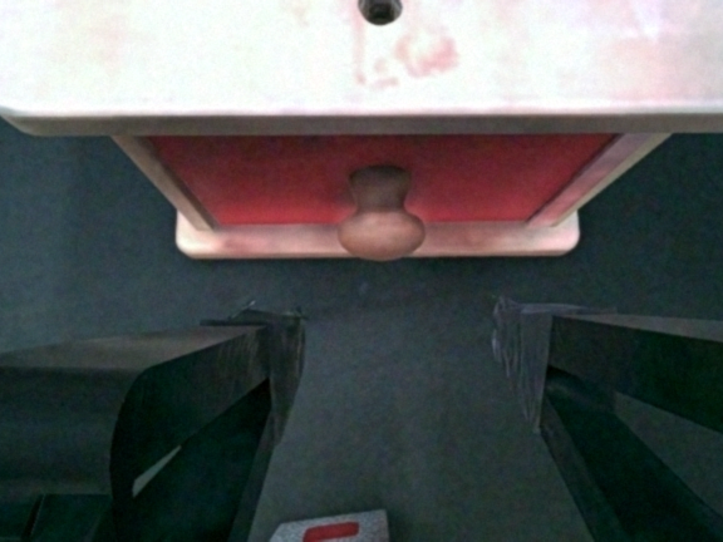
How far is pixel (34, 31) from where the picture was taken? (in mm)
Around 98 mm
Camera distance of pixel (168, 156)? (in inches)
Around 5.3 in
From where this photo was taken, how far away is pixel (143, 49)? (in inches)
Around 3.8 in
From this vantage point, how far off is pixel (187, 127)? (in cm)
Around 9.9 cm
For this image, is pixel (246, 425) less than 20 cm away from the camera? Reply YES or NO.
YES
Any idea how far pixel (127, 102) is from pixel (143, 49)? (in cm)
Around 1.1 cm
